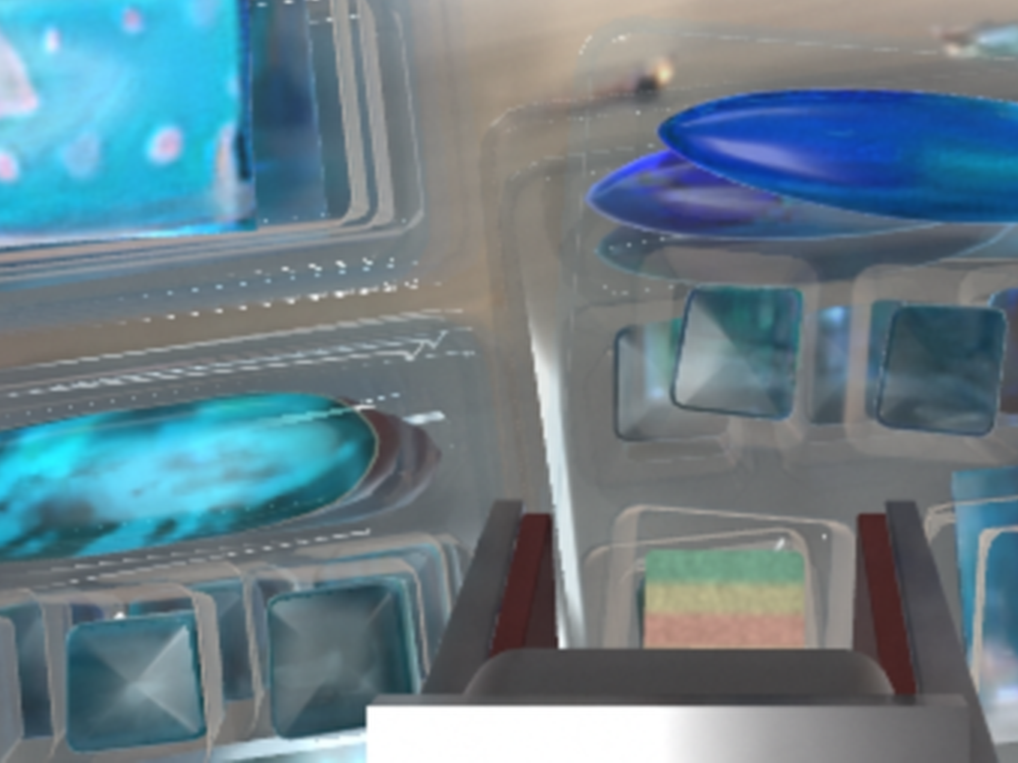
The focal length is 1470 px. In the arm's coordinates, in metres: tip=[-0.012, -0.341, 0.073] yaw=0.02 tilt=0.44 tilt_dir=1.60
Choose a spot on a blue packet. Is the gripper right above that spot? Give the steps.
Blue packet: at (55, 139)
Going straight down, the gripper lands at: (710, 544)
Offset right in the image ≈ -0.087 m
Offset up in the image ≈ 0.055 m
Image right, in the arm's axes = (cos(yaw), sin(yaw)) = (cos(0.02), sin(0.02)) = (1.000, 0.020)
Image up, in the arm's axes = (-sin(yaw), cos(yaw)) = (-0.020, 1.000)
Move = offset right × image right + offset up × image up = -0.087 × (1.000, 0.020) + 0.055 × (-0.020, 1.000) = (-0.088, 0.053) m
New position = tip + move = (-0.012, -0.341) + (-0.088, 0.053) = (-0.100, -0.288) m
Length of the move = √((-0.088)² + 0.053²) = 0.103 m
Lined up (within 0.02 m)? 0.103 ≥ 0.02, so no
